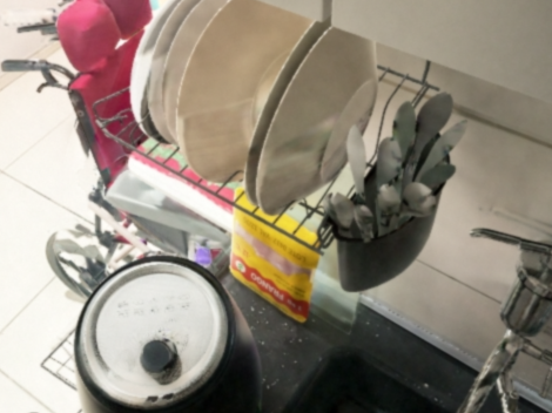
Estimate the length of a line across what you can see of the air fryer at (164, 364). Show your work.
True size ≈ 25.6 cm
Opposite edges: (74, 364), (260, 364)
Size in the image = 260 - 74 = 186 px
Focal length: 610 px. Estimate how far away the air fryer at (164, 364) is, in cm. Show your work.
Depth = focal length · true size / size in the image = 610 · 25.6 / 186 = 84.0 cm
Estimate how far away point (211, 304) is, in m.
0.835
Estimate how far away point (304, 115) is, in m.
0.569
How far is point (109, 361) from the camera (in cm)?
79.5
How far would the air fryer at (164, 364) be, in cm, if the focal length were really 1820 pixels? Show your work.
Depth = focal length · true size / size in the image = 1820 · 25.6 / 186 = 250.5 cm
